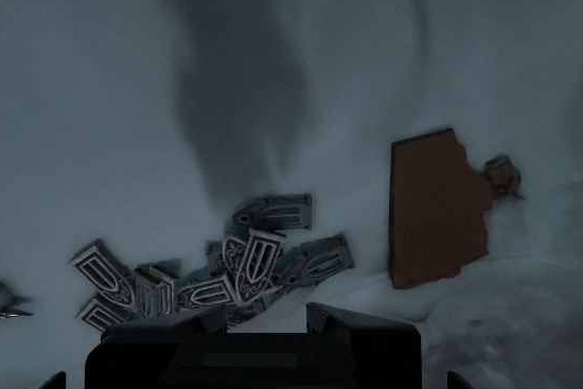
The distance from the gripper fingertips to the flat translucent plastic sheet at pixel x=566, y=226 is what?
About 32.6 centimetres straight-line.
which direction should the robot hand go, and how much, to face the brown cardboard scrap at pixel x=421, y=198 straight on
14.9 centimetres to the right and 5.6 centimetres up to line up with the brown cardboard scrap at pixel x=421, y=198.
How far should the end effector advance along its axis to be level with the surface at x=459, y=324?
The surface at x=459, y=324 is 14.5 centimetres ahead.
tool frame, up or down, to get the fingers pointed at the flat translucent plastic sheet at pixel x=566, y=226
To aim directly at the flat translucent plastic sheet at pixel x=566, y=226, the end effector must shift, in its own frame, up.
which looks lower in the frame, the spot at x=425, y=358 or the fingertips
The spot at x=425, y=358 is lower in the frame.
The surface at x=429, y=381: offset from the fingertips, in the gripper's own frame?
The fingertips will meet the surface at x=429, y=381 after a gripper-frame move of 15.7 centimetres to the right, 12.6 centimetres down and 12.6 centimetres forward.
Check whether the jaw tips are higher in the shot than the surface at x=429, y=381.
Yes.
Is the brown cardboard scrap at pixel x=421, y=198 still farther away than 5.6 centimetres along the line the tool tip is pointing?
yes
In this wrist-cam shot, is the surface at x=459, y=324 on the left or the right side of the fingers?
Hmm, right.
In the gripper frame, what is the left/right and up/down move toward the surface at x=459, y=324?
To center the surface at x=459, y=324 on the tool axis, the gripper moves 20.0 centimetres to the right and 8.1 centimetres down.
